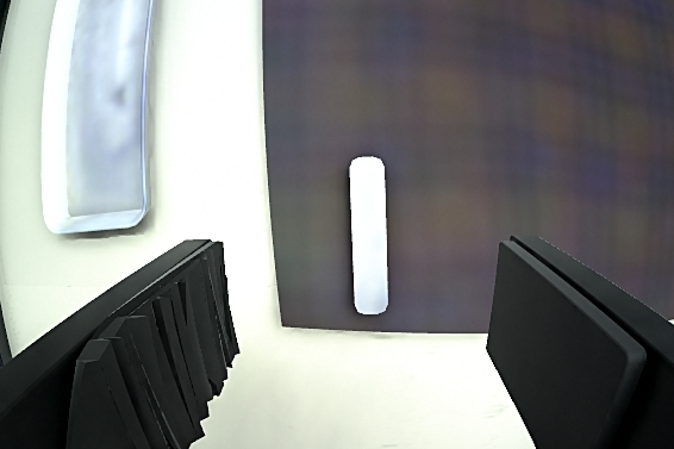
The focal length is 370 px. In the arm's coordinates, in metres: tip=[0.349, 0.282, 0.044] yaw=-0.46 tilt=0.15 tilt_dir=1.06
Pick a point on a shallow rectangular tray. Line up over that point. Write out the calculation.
Shallow rectangular tray: pixel (82, 182)
Going straight down, the gripper lands at: (360, 242)
Offset right in the picture ~ -0.167 m
Offset up in the picture ~ 0.038 m
Picture right, in the arm's axes = (cos(yaw), sin(yaw)) = (cos(-0.46), sin(-0.46)) = (0.896, -0.444)
Picture up, in the arm's axes = (-sin(yaw), cos(yaw)) = (0.444, 0.896)
Move = offset right * picture right + offset up * picture up = -0.167 * (0.896, -0.444) + 0.038 * (0.444, 0.896) = (-0.133, 0.108) m
Target = tip + move = (0.349, 0.282) + (-0.133, 0.108) = (0.216, 0.390) m
Distance to move = sqrt((-0.133)**2 + 0.108**2) = 0.171 m
Already lined up (within 0.02 m)? 0.171 >= 0.02, so no
